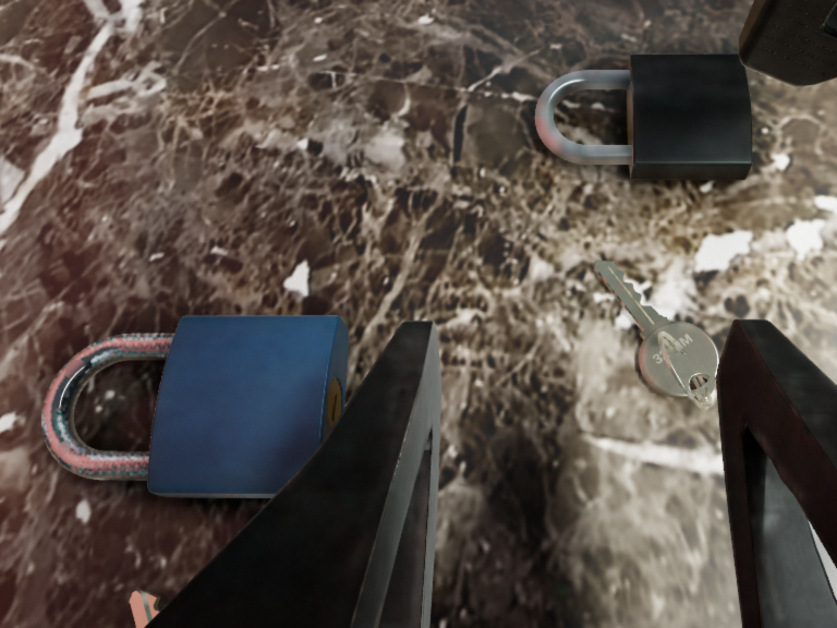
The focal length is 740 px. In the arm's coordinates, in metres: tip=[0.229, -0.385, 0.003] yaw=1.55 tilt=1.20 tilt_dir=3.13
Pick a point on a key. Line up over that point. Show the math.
Key: at (664, 352)
Where the gripper would land: (568, 449)
Offset right in the image: about 0.020 m
Offset up in the image: about 0.015 m
Image right, in the arm's axes = (cos(yaw), sin(yaw)) = (cos(1.55), sin(1.55)) = (0.021, 1.000)
Image up, in the arm's axes = (-sin(yaw), cos(yaw)) = (-1.000, 0.021)
Move = offset right * image right + offset up * image up = 0.020 * (0.021, 1.000) + 0.015 * (-1.000, 0.021) = (-0.015, 0.020) m
New position = tip + move = (0.229, -0.385) + (-0.015, 0.020) = (0.214, -0.365) m
Length of the move = sqrt((-0.015)^2 + 0.020^2) = 0.025 m
Lined up already (within 0.02 m)? 0.025 >= 0.02, so no
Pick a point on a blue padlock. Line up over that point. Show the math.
Blue padlock: at (243, 408)
Where the gripper would land: (568, 449)
Offset right in the image: about -0.064 m
Offset up in the image: about 0.005 m
Image right, in the arm's axes = (cos(yaw), sin(yaw)) = (cos(1.55), sin(1.55)) = (0.021, 1.000)
Image up, in the arm's axes = (-sin(yaw), cos(yaw)) = (-1.000, 0.021)
Move = offset right * image right + offset up * image up = -0.064 * (0.021, 1.000) + 0.005 * (-1.000, 0.021) = (-0.006, -0.064) m
New position = tip + move = (0.229, -0.385) + (-0.006, -0.064) = (0.223, -0.449) m
Length of the move = sqrt((-0.006)^2 + (-0.064)^2) = 0.064 m
Lined up already (within 0.02 m)? 0.064 >= 0.02, so no
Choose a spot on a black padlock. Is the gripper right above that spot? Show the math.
Black padlock: at (674, 97)
Where the gripper would land: (568, 449)
Offset right in the image: about 0.027 m
Offset up in the image: about 0.080 m
Image right, in the arm's axes = (cos(yaw), sin(yaw)) = (cos(1.55), sin(1.55)) = (0.021, 1.000)
Image up, in the arm's axes = (-sin(yaw), cos(yaw)) = (-1.000, 0.021)
Move = offset right * image right + offset up * image up = 0.027 * (0.021, 1.000) + 0.080 * (-1.000, 0.021) = (-0.079, 0.029) m
New position = tip + move = (0.229, -0.385) + (-0.079, 0.029) = (0.150, -0.356) m
Length of the move = sqrt((-0.079)^2 + 0.029^2) = 0.084 m
Lined up (within 0.02 m)? 0.084 >= 0.02, so no
